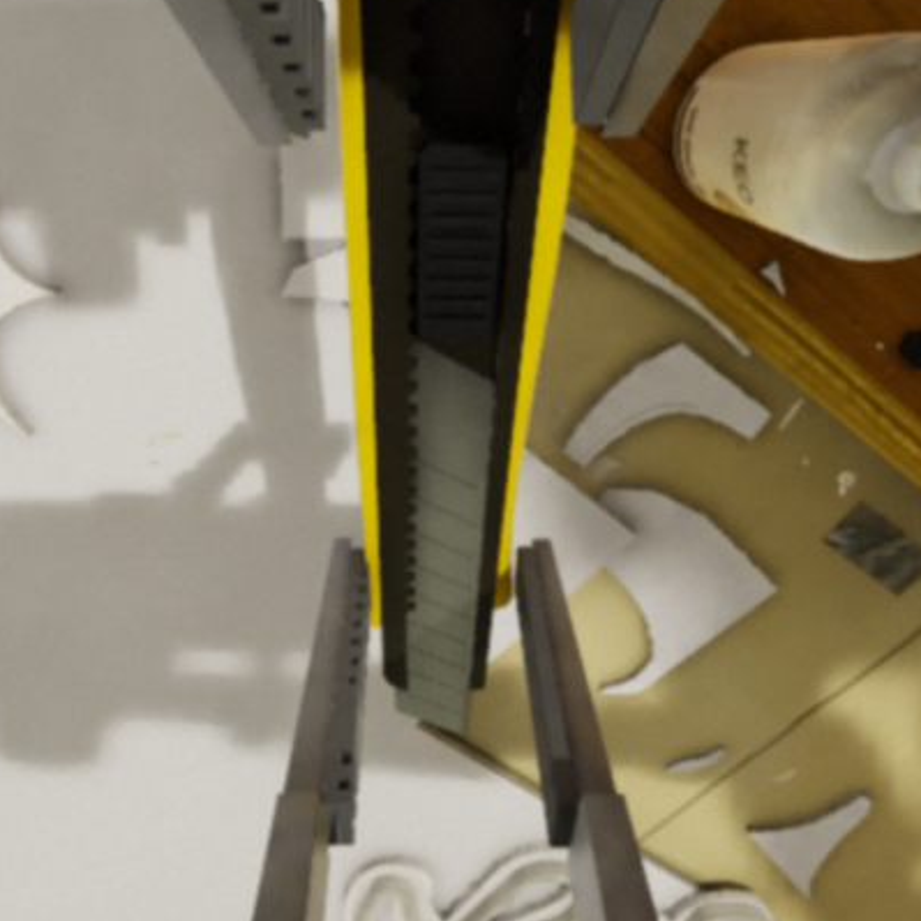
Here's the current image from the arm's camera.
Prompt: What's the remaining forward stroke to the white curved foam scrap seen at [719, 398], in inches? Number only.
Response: 5.8

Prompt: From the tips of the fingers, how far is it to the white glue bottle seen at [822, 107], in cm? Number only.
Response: 14.0

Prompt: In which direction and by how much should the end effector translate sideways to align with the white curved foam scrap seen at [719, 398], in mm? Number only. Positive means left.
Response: -116

